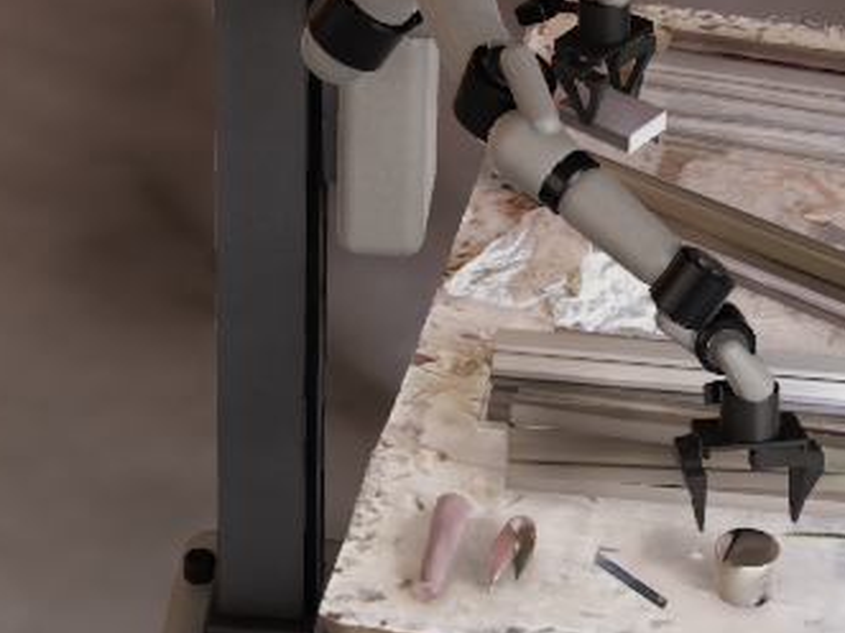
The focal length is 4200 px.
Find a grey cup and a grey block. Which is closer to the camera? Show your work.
Grey cup: at (741, 552), depth: about 409.6 cm
Grey block: at (626, 121), depth: about 458.4 cm
Compare the depths: 409.6 < 458.4
Closer to the camera: grey cup
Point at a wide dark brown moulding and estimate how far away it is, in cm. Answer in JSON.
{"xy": [733, 238], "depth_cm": 449.5}
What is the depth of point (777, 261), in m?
4.463
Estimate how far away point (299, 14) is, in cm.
439.3
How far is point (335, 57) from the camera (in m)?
4.251
